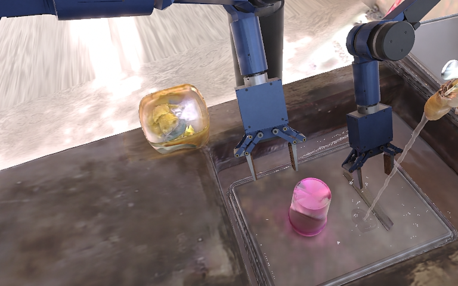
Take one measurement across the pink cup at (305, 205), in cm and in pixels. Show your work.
Physical size ≈ 7.7 cm
Opposite edges: (291, 203), (327, 210)
Size in the image = √((327 - 291)² + (210 - 203)²) = 37 px
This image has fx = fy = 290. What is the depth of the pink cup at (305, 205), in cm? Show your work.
Depth = focal length · physical size / size in the image = 290 · 7.7 / 37 = 60.4 cm
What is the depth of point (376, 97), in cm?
57.8
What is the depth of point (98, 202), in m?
0.703
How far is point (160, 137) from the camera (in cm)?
73.7
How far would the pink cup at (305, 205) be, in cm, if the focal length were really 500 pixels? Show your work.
Depth = focal length · physical size / size in the image = 500 · 7.7 / 37 = 104.1 cm
